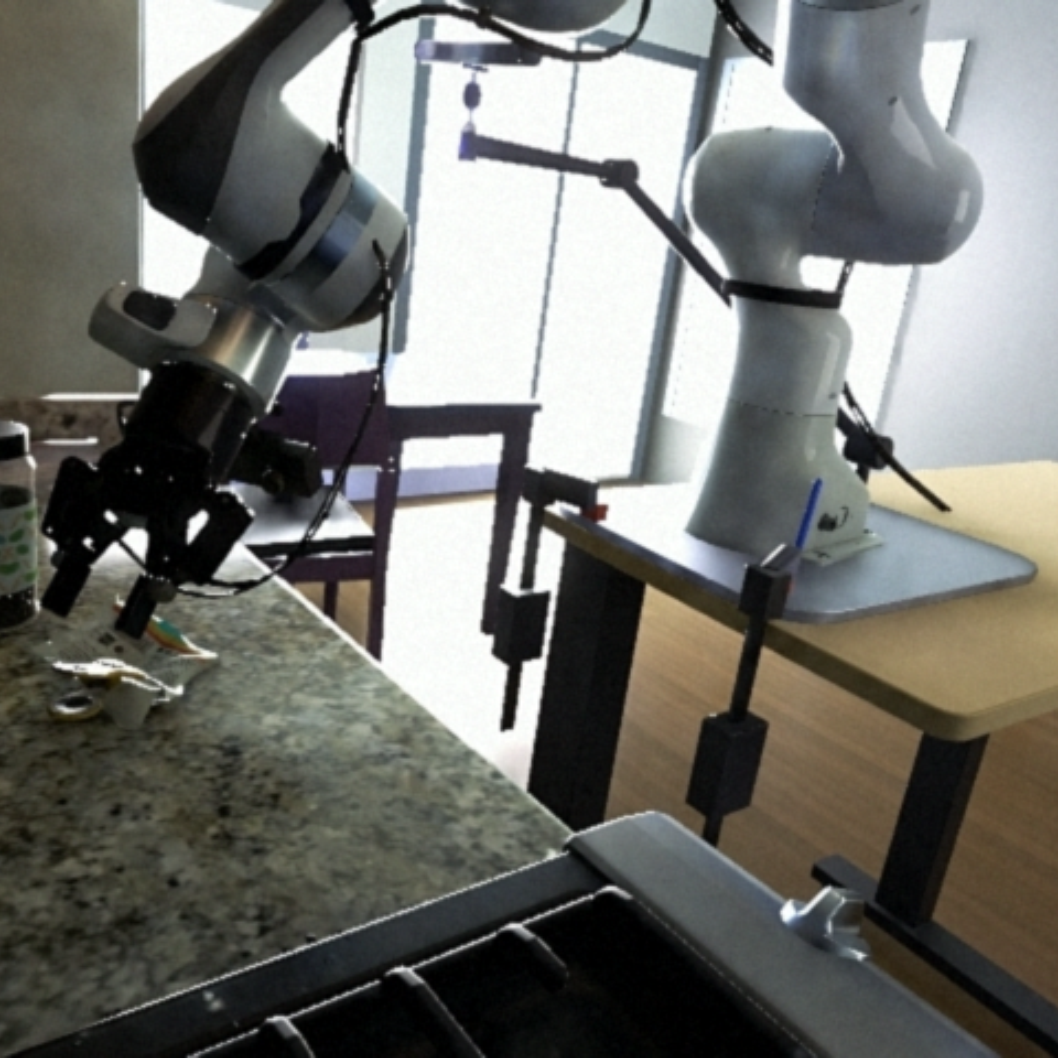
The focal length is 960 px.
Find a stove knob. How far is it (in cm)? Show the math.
Location: (825, 933)
Endpoints: (782, 910), (861, 926)
Apparent span = sqrt((861 - 782)^2 + (926 - 910)^2) = 81 px
Real span ≈ 4.2 cm
Distance = focal length * real span / apparent span = 960 * 4.2 / 81 = 49.8 cm
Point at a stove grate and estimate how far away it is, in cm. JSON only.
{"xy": [419, 999], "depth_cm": 39.2}
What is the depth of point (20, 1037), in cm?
38.5
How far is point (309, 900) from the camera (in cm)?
47.7
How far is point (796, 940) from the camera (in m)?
0.46
